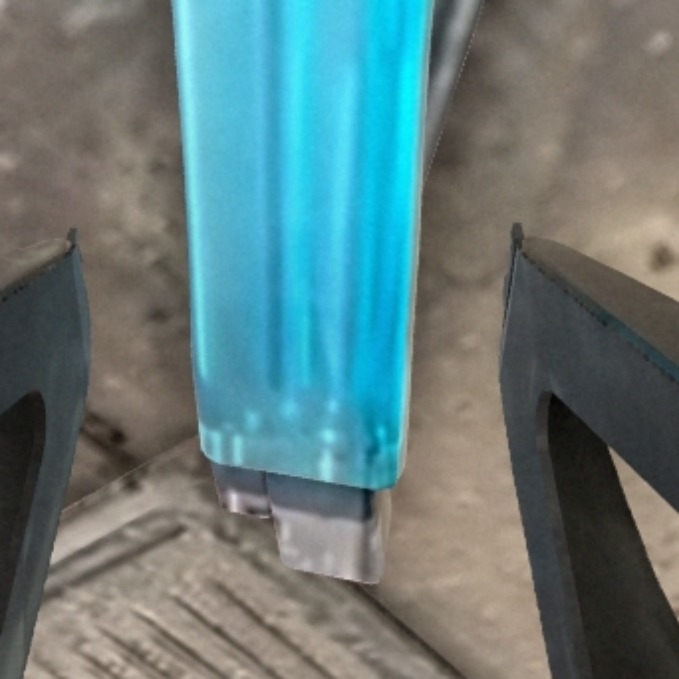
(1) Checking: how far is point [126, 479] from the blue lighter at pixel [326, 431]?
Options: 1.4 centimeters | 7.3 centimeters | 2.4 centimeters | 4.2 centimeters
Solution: 4.2 centimeters
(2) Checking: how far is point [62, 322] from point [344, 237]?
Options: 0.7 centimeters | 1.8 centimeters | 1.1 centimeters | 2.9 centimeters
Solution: 2.9 centimeters
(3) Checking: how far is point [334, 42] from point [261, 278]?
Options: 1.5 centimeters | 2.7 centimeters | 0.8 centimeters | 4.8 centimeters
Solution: 2.7 centimeters
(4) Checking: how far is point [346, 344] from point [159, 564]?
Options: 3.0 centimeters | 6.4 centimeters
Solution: 6.4 centimeters
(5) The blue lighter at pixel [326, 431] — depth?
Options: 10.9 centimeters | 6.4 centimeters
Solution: 10.9 centimeters
